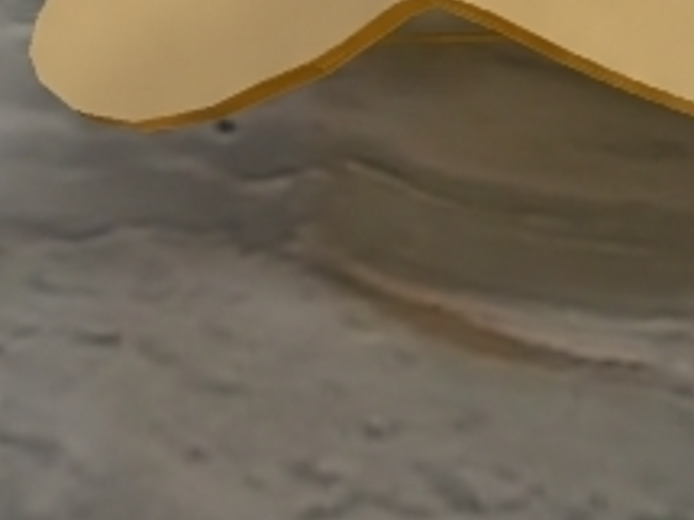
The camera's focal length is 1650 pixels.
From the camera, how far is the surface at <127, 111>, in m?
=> Approx. 0.096 m
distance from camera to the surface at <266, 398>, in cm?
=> Approx. 11.7 cm
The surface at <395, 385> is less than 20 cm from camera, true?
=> Yes
